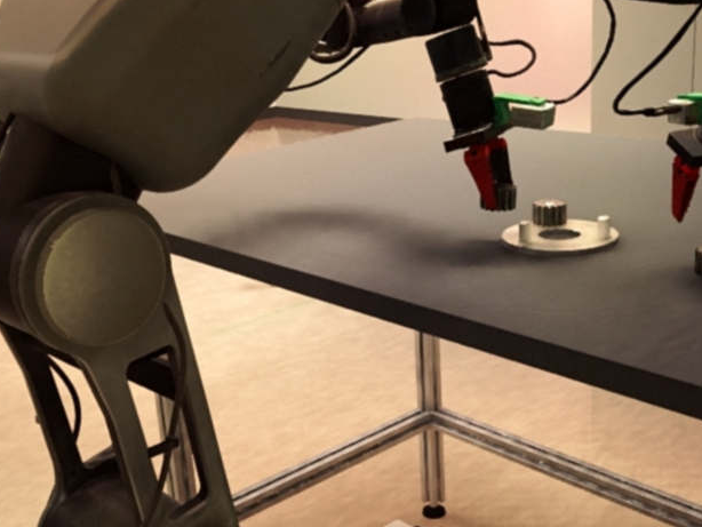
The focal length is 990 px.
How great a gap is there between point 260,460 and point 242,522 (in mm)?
303

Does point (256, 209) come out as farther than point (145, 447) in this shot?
Yes

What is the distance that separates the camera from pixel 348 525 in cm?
226.1

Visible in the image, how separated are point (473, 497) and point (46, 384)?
1.636 metres

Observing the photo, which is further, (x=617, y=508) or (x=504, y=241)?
(x=617, y=508)

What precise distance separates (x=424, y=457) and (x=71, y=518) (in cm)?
143.3

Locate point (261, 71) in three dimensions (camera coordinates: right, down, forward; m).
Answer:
(-0.069, -0.147, 0.756)

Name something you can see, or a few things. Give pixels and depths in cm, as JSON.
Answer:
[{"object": "silver carrier plate", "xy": [516, 234], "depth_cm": 121.2}, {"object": "steel gear", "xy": [555, 216], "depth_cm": 123.2}]

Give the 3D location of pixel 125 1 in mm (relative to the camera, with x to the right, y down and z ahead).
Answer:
(-160, -185, 696)

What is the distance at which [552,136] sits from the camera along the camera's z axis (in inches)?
73.10

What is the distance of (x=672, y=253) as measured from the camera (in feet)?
3.706

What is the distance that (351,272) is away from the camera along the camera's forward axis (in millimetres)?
1134

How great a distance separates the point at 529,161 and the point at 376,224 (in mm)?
434

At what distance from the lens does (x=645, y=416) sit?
2.697 m

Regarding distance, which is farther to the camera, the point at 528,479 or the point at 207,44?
the point at 528,479

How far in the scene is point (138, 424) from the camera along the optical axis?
779mm

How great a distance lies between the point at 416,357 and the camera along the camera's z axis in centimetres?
217.5

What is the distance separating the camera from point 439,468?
2248mm
